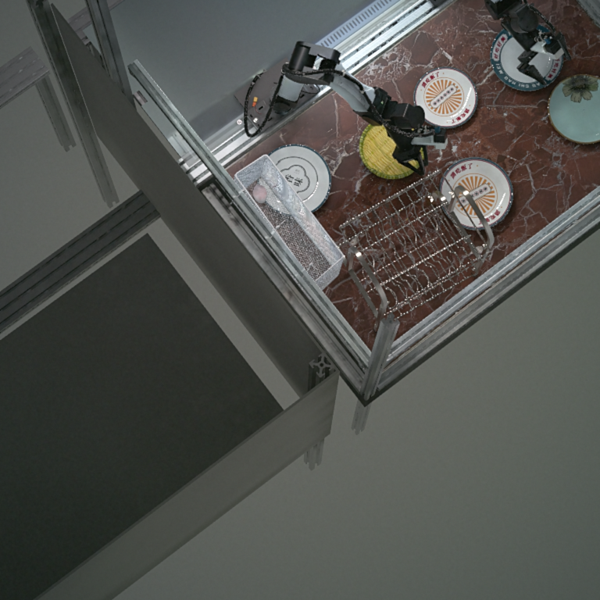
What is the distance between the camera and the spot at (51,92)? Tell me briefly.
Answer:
5.10 metres or so.
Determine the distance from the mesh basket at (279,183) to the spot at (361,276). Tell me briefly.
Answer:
About 0.41 metres apart.
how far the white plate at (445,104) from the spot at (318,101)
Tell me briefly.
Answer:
The distance is about 0.35 metres.
